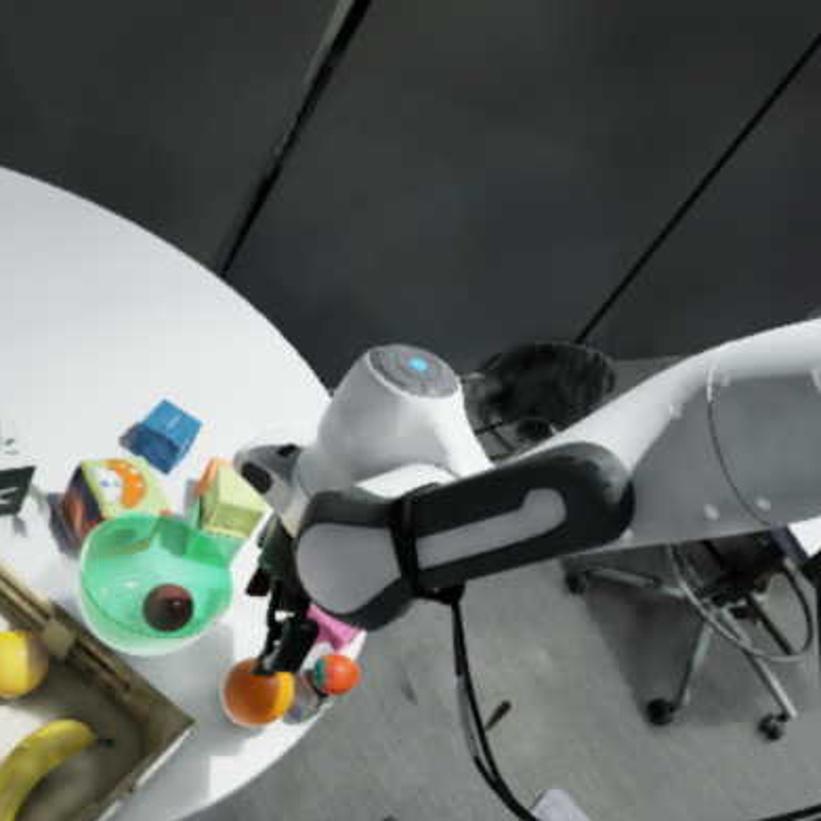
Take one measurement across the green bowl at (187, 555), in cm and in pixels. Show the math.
Physical size ~ 15.5 cm
Edge pixels: (77, 583), (232, 583)
Apparent size = 232 - 77 = 155 px
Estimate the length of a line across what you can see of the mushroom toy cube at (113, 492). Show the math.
Physical size ~ 10.6 cm
Edge pixels: (60, 516), (153, 475)
Apparent size = sqrt((153 - 60)**2 + (516 - 475)**2) = 102 px
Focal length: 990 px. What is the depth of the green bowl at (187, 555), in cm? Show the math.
Distance from the camera = focal length * physical size / apparent size = 990 * 15.5 / 155 = 99.0 cm
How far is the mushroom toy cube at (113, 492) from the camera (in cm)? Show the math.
Distance from the camera = focal length * physical size / apparent size = 990 * 10.6 / 102 = 102.9 cm
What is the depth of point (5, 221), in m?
1.320
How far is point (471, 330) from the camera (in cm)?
280.1
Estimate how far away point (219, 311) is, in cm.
142.9
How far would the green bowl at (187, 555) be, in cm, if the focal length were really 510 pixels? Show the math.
Distance from the camera = focal length * physical size / apparent size = 510 * 15.5 / 155 = 51.0 cm
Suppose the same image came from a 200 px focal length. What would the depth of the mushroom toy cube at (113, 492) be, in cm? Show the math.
Distance from the camera = focal length * physical size / apparent size = 200 * 10.6 / 102 = 20.8 cm
